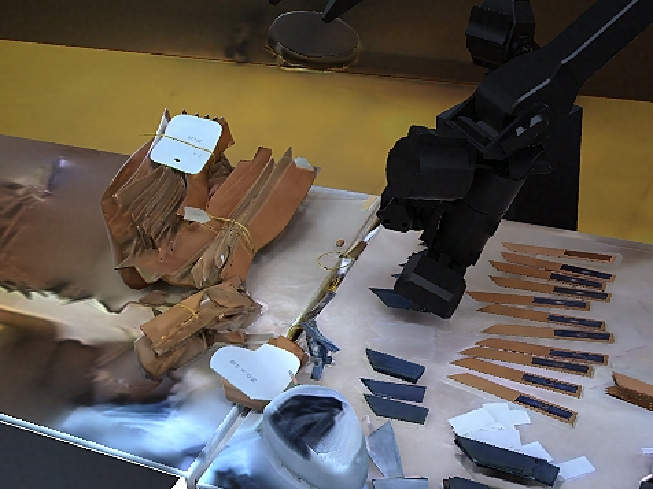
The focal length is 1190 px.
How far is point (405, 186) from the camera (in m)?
1.096
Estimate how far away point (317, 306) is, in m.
1.313
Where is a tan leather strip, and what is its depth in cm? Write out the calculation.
Location: (517, 260)
Edge pixels: (502, 255), (614, 278)
Apparent size = sqrt((614 - 502)^2 + (278 - 255)^2) = 114 px
True size: about 12.5 cm
Depth = focal length * true size / apparent size = 1190 * 12.5 / 114 = 130.5 cm
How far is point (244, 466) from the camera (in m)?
1.114
